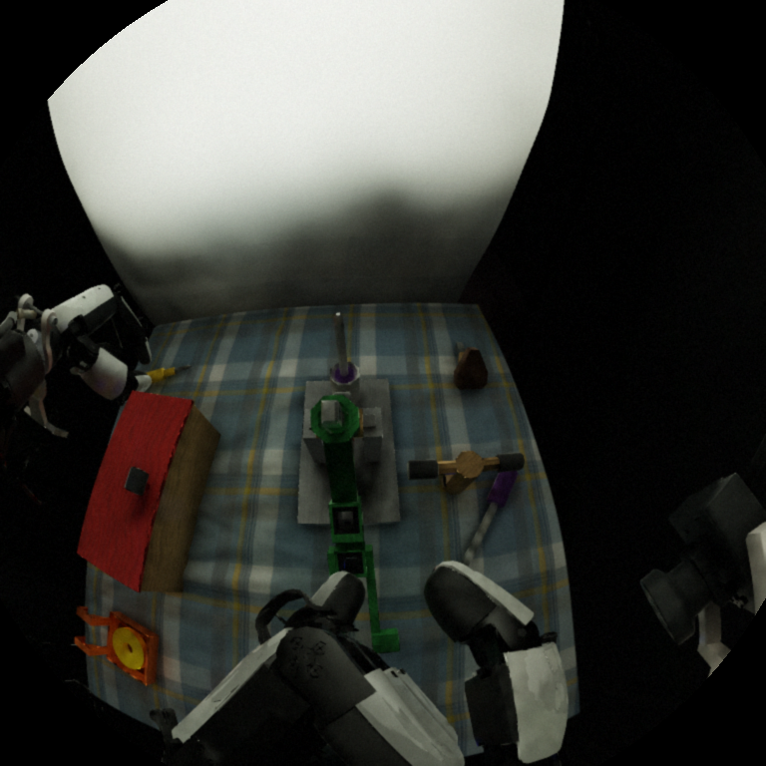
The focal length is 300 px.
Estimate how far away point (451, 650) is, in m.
0.173
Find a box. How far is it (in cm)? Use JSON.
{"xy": [146, 489], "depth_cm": 16.9}
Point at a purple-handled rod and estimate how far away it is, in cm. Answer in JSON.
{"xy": [505, 487], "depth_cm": 24.0}
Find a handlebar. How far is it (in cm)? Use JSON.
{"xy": [457, 471], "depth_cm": 21.4}
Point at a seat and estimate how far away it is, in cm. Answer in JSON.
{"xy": [470, 372], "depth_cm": 30.4}
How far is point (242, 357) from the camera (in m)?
0.334
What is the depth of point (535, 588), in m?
0.200
